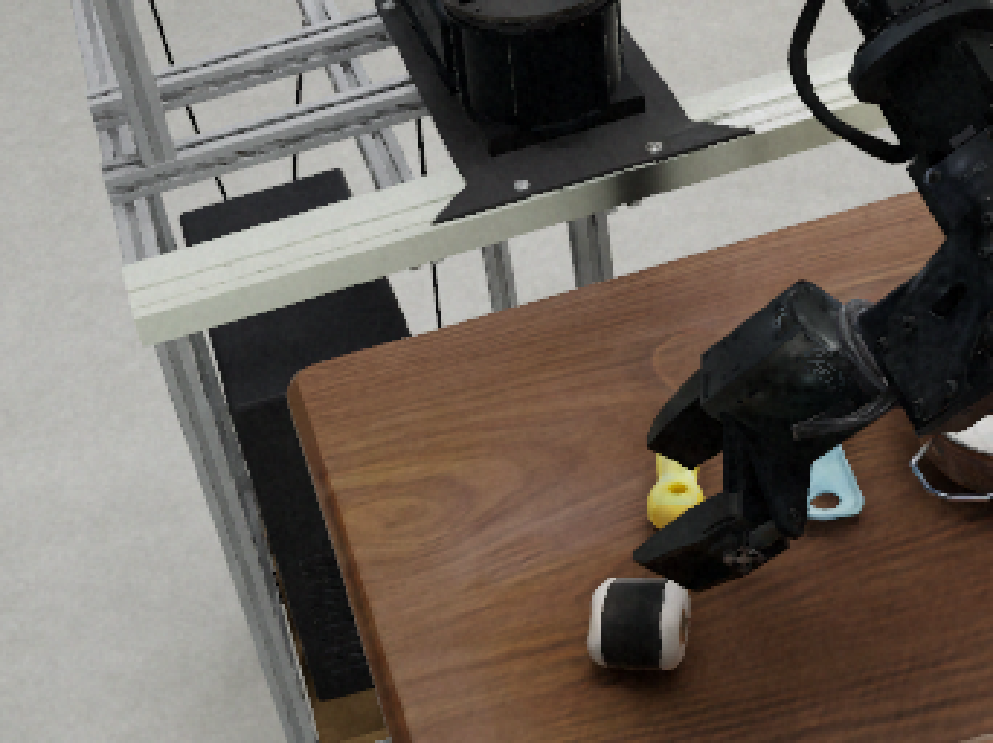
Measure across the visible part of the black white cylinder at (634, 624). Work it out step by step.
True size ≈ 3.7 cm
Endpoints: (590, 624), (688, 624)
Size in the image = 688 − 590 = 98 px
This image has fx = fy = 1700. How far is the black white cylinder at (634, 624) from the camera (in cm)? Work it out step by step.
Depth = focal length × true size / size in the image = 1700 × 3.7 / 98 = 64.2 cm
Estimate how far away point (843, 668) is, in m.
0.648
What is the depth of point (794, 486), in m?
0.577
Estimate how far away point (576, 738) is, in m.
0.652
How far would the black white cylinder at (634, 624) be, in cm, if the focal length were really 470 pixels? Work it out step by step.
Depth = focal length × true size / size in the image = 470 × 3.7 / 98 = 17.7 cm
